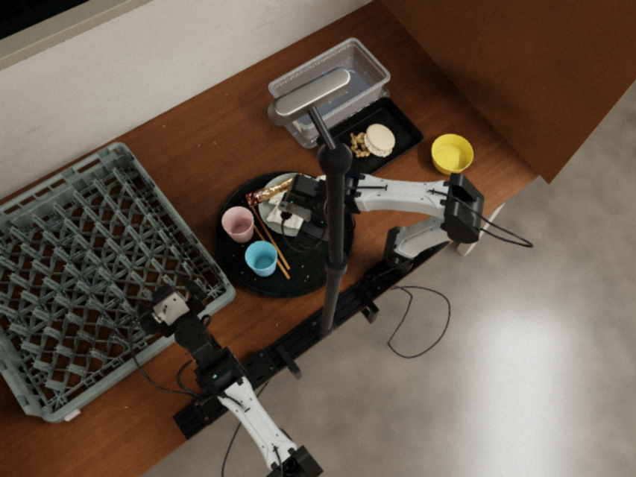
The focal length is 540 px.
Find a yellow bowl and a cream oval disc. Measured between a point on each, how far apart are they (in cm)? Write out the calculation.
Yellow bowl: at (455, 159), depth ≈ 156.1 cm
Cream oval disc: at (375, 136), depth ≈ 152.7 cm
Offset in the image plane ≈ 24.0 cm
Depth offset = 156.1 - 152.7 = 3.4 cm
Total distance = √(offset in the image plane² + depth offset²) = √(24.0² + 3.4²) = 24.2 cm
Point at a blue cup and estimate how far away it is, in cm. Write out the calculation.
Pixel: (258, 257)
Edges: (261, 240), (261, 275)
Apparent size = 275 - 240 = 35 px
Real size ≈ 8.7 cm
Distance from the camera = focal length × real size / apparent size = 540 × 8.7 / 35 = 134.2 cm
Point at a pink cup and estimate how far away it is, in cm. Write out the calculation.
Pixel: (241, 217)
Edges: (227, 210), (252, 236)
Apparent size = √((252 - 227)² + (236 - 210)²) = 36 px
Real size ≈ 9.0 cm
Distance from the camera = focal length × real size / apparent size = 540 × 9.0 / 36 = 135.0 cm
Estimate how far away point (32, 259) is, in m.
1.34
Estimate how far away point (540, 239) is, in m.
2.32
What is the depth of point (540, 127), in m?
1.45
